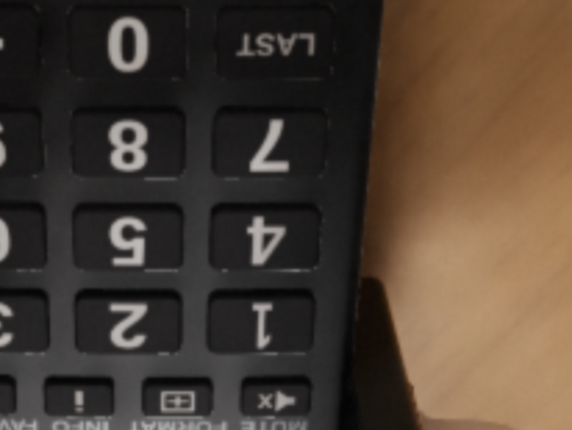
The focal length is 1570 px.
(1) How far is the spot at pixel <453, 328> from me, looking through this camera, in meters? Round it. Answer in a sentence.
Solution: From the lens, the spot at pixel <453, 328> is about 0.20 meters away.
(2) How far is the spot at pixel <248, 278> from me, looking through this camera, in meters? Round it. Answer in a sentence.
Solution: From the lens, the spot at pixel <248, 278> is about 0.16 meters away.
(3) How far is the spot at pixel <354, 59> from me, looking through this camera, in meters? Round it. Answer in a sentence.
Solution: From the lens, the spot at pixel <354, 59> is about 0.15 meters away.
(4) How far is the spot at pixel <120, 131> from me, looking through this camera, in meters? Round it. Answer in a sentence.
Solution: From the lens, the spot at pixel <120, 131> is about 0.15 meters away.
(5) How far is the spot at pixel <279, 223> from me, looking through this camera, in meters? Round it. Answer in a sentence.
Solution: From the lens, the spot at pixel <279, 223> is about 0.16 meters away.
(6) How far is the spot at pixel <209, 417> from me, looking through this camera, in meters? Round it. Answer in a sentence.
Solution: From the lens, the spot at pixel <209, 417> is about 0.17 meters away.
